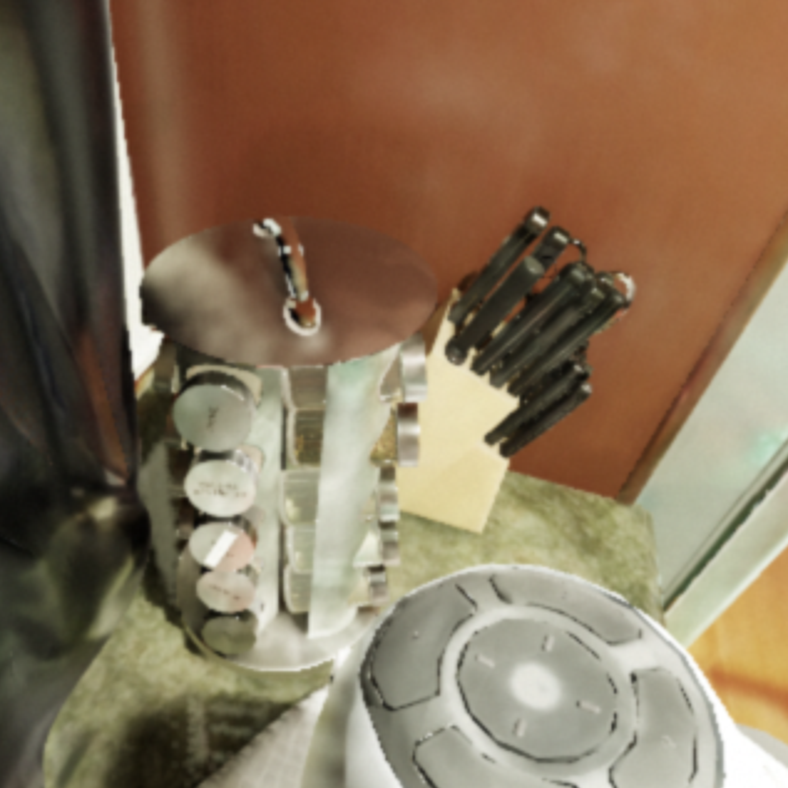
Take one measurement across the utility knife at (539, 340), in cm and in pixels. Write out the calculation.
Physical size: about 12.1 cm
Edges: (491, 385), (603, 283)
Apparent size = sqrt((603 - 491)^2 + (385 - 283)^2) = 151 px
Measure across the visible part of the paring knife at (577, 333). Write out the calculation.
Physical size: about 12.0 cm
Edges: (509, 394), (622, 293)
Apparent size = sqrt((622 - 509)^2 + (394 - 293)^2) = 152 px
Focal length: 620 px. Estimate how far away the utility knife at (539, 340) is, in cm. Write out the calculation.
Distance = focal length * physical size / apparent size = 620 * 12.1 / 151 = 49.7 cm
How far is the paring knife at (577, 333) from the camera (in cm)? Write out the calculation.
Distance = focal length * physical size / apparent size = 620 * 12.0 / 152 = 48.9 cm
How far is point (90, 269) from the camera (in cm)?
39.6
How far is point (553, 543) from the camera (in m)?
0.667
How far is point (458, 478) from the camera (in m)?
0.617
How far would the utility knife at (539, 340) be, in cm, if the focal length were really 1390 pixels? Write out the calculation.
Distance = focal length * physical size / apparent size = 1390 * 12.1 / 151 = 111.4 cm
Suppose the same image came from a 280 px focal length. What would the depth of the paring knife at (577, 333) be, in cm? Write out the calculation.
Distance = focal length * physical size / apparent size = 280 * 12.0 / 152 = 22.1 cm
